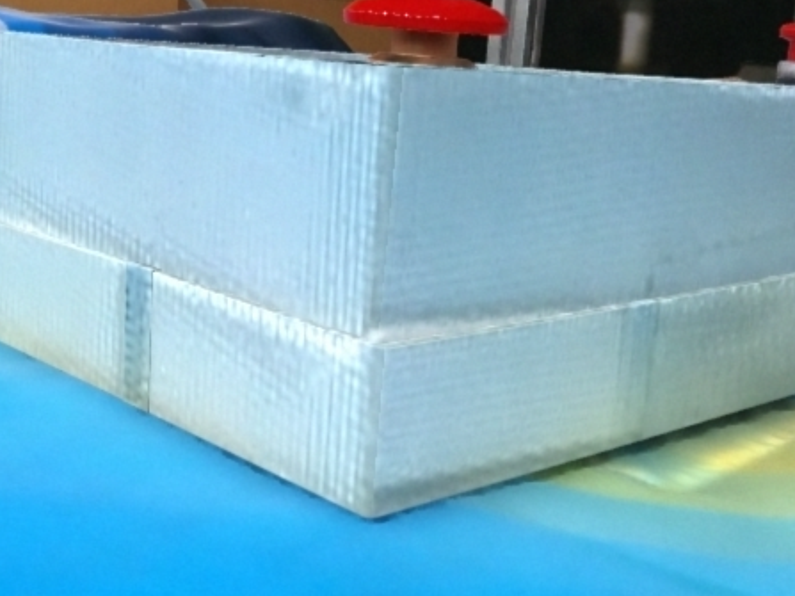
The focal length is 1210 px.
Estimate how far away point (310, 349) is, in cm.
21.5
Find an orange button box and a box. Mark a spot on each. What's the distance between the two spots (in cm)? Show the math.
Orange button box: pixel (427, 27), depth ≈ 27.9 cm
Box: pixel (265, 401), depth ≈ 22.7 cm
Offset in the image plane ≈ 9.1 cm
Depth offset = 27.9 − 22.7 = 5.2 cm
Distance = √(offset in the image plane² + depth offset²) = √(9.1² + 5.2²) = 10.5 cm
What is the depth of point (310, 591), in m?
0.180
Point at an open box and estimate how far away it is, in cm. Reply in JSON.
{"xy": [157, 177], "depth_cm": 25.0}
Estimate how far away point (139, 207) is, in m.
0.257
